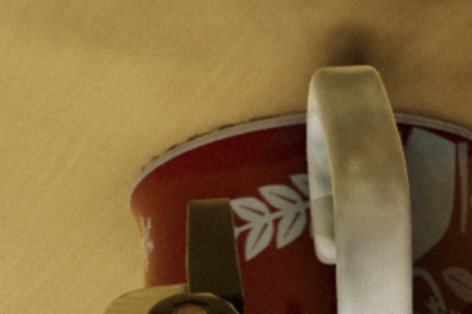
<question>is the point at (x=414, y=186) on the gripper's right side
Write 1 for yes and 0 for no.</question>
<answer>1</answer>
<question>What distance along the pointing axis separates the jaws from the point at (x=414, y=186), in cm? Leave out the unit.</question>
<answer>3.2</answer>
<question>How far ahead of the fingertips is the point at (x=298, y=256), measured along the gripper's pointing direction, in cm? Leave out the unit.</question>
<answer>2.1</answer>
